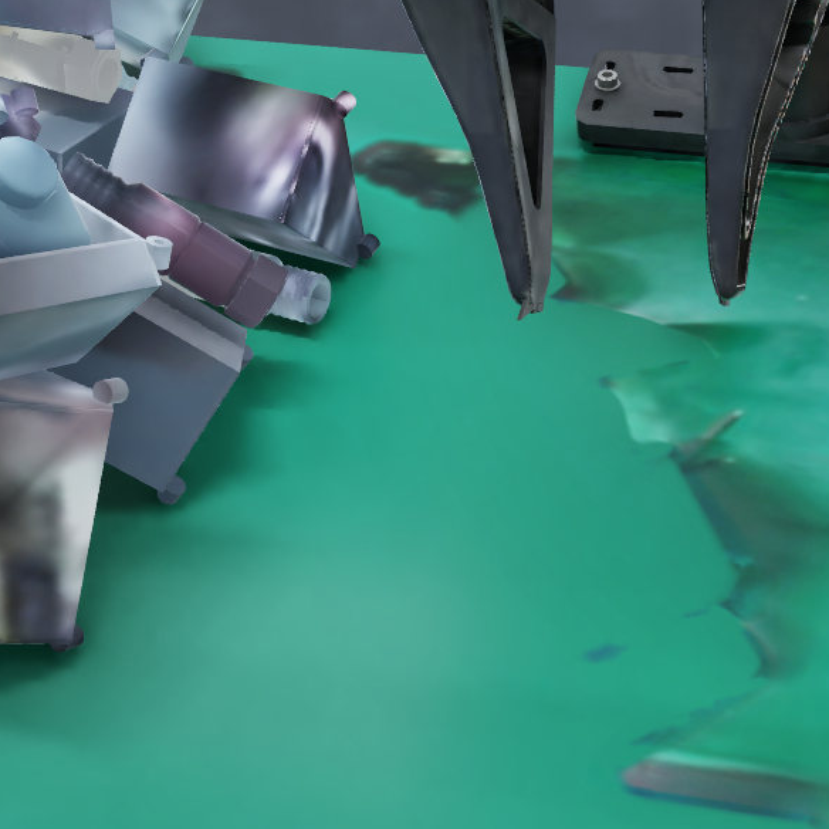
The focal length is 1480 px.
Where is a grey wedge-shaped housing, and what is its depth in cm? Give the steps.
Position in the image: (281, 149)
Edges: (123, 121), (354, 181)
Size in pixels = sqrt((354 - 123)**2 + (181 - 121)**2) = 239 px
Physical size ~ 9.8 cm
Distance = focal length * physical size / size in pixels = 1480 * 9.8 / 239 = 60.7 cm
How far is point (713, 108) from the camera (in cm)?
28.7
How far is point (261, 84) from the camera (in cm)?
61.2
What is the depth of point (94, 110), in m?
0.668
